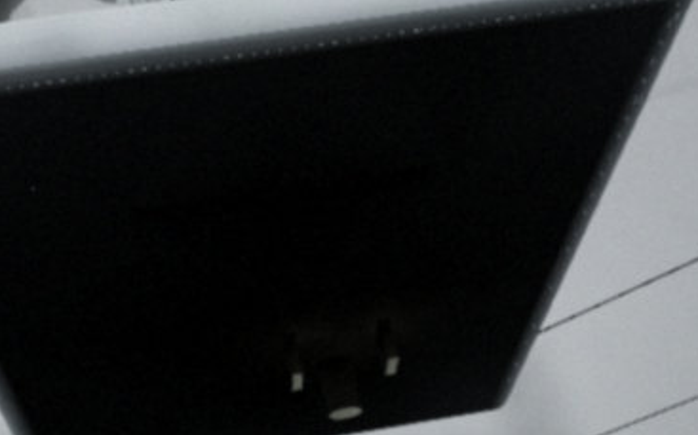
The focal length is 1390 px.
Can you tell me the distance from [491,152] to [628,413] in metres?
0.29

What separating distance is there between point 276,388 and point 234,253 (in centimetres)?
4.8

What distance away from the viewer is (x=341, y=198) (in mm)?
147

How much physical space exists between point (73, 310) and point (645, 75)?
0.229 ft

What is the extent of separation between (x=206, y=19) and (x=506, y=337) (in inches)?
3.67

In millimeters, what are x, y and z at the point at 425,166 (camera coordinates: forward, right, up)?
(144, 8, 5)

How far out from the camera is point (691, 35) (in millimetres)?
484

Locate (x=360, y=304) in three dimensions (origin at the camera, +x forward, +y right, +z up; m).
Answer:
(0.175, 0.001, -0.011)

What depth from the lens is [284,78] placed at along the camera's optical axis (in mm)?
123

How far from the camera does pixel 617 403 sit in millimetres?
424

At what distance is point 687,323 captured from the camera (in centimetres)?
43.6

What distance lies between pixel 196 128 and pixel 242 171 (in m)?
0.01

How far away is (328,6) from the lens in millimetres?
118

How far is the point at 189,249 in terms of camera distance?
0.15 m

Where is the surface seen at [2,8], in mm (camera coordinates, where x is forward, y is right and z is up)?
(476, -120, 72)

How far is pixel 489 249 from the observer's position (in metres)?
0.17

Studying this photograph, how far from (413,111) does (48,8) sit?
36.6 centimetres

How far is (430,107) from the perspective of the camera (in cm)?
13.3
